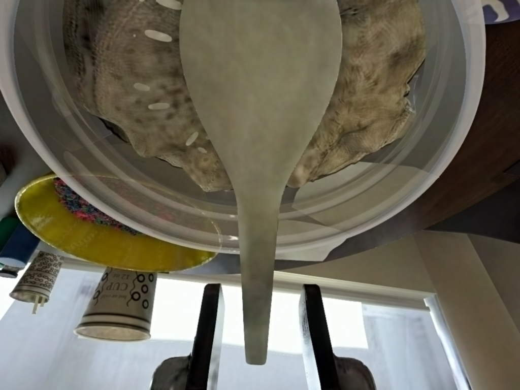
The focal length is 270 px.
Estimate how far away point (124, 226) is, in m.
0.309
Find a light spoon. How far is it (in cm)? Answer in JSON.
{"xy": [264, 80], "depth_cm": 7.1}
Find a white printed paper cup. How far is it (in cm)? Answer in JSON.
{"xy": [115, 295], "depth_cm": 33.0}
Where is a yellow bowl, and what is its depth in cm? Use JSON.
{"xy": [113, 253], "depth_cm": 31.5}
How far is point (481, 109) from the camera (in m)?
0.223
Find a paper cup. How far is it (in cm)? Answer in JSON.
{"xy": [32, 280], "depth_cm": 71.7}
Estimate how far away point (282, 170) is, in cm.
7.6
